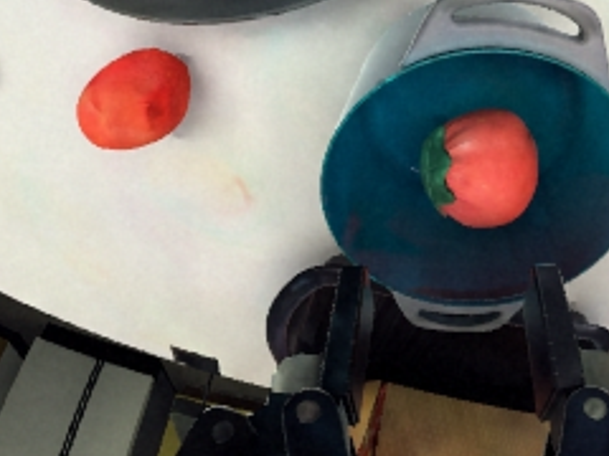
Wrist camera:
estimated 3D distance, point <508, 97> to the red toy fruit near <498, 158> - 4.3 centimeters.
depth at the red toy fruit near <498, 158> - 16.9 centimeters.
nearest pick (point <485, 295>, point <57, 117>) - Point <485, 295>.
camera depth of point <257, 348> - 39.9 centimeters.
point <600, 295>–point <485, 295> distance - 16.2 centimeters.
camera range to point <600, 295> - 27.2 centimeters.
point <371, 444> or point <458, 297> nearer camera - Point <458, 297>.
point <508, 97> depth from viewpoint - 19.1 centimeters.
